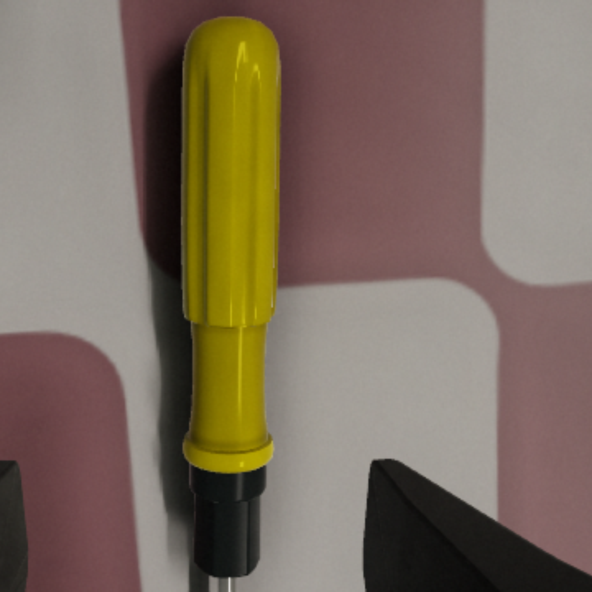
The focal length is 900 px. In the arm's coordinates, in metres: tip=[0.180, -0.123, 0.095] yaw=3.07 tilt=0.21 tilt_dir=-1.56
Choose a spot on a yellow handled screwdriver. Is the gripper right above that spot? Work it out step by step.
Yellow handled screwdriver: at (227, 232)
Going straight down, the gripper lands at: (208, 348)
Offset right in the picture: about 0.003 m
Offset up in the picture: about 0.021 m
Picture right, in the arm's axes = (cos(yaw), sin(yaw)) = (cos(3.07), sin(3.07)) = (-0.997, 0.072)
Picture up, in the arm's axes = (-sin(yaw), cos(yaw)) = (-0.072, -0.997)
Move = offset right * picture right + offset up * picture up = 0.003 * (-0.997, 0.072) + 0.021 * (-0.072, -0.997) = (-0.005, -0.021) m
Goal = tip + move = (0.180, -0.123) + (-0.005, -0.021) = (0.175, -0.144) m
Distance to move = sqrt((-0.005)^2 + (-0.021)^2) = 0.022 m
Lined up (within 0.02 m)? 0.022 >= 0.02, so no
